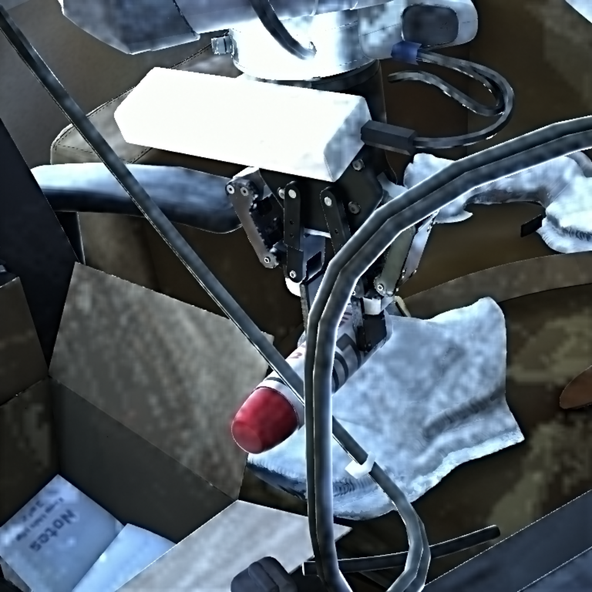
(1) In this picture, how far from the camera is point (149, 18) (centimetres)? Answer in JSON.
Solution: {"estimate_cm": 58.5}
(2) What's the distance to point (481, 406) from the camera position (centimetres)? Answer in JSON.
Solution: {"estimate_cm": 115.3}
(3) Estimate how far from the lens point (428, 415) is. Report lengths in centimetres. Answer in JSON.
Solution: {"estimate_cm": 113.4}
(4) Between point (149, 18) and point (428, 415), how far is it (centimetres)? Answer in JSON.
Solution: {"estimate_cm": 61.5}
(5) closer one? point (193, 166) / point (177, 135)
Answer in JSON.
Solution: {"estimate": "point (177, 135)"}
(6) Determine whether point (428, 146) is positioned at a distance of less than 30cm from the camera. Answer in JSON.
Solution: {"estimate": false}
